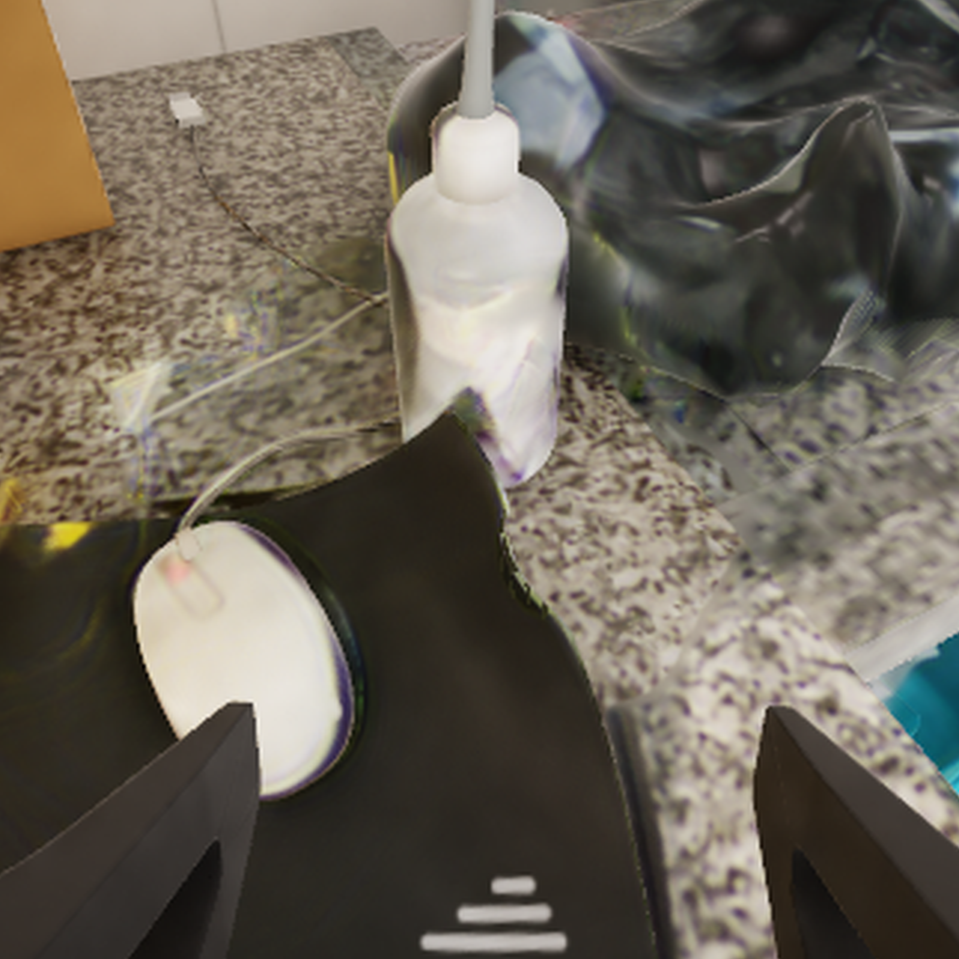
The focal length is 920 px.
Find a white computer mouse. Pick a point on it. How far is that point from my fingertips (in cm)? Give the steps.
Where the fingertips would meet: at (505, 747), depth ≈ 10.9 cm
White computer mouse: at (257, 615), depth ≈ 25.6 cm
Forward = object depth − fingertip depth = 25.6 − 10.9 = 14.7 cm
Right of the fingertips ≈ -7.0 cm
Down from the fingertips ≈ 2.3 cm
Straight-line distance = √(forward² + right² + down²) = √(14.7² + (-7.0)² + 2.3²) = 16.4 cm
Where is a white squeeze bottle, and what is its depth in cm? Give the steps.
Pixel: (480, 332)
Edge pixels: (393, 330), (562, 330)
Size in the image = 562 − 393 = 169 px
Physical size ≈ 5.4 cm
Distance from the camera = focal length × physical size / size in the image = 920 × 5.4 / 169 = 29.4 cm
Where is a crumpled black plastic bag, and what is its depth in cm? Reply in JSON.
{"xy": [781, 224], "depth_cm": 31.0}
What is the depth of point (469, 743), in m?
0.25
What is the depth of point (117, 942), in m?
0.07
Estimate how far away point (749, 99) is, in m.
0.43
